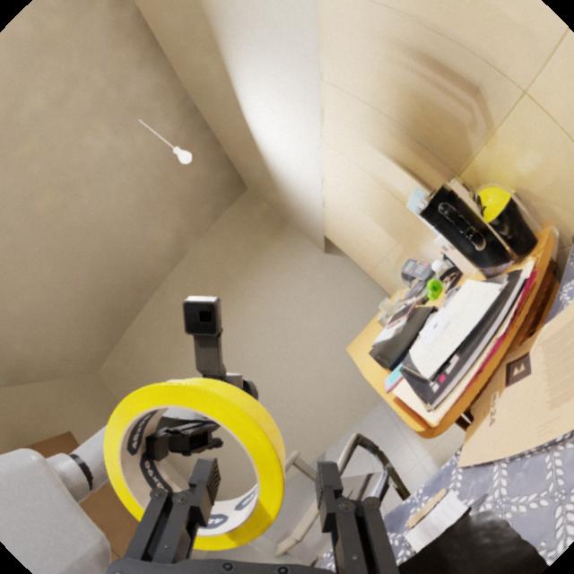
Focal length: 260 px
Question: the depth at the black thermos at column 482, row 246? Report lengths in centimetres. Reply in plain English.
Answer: Looking through the camera, the black thermos at column 482, row 246 is about 41.8 centimetres away.

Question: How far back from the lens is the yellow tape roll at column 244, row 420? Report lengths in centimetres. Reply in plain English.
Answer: The estimated depth of the yellow tape roll at column 244, row 420 from the camera is 11.6 centimetres.

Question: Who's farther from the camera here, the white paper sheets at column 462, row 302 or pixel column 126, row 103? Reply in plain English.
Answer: Looking at the white paper sheets at column 462, row 302 and pixel column 126, row 103, the one further back is pixel column 126, row 103.

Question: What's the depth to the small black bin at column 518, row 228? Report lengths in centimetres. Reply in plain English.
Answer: The z-distance from the camera to the small black bin at column 518, row 228 is 37.8 centimetres.

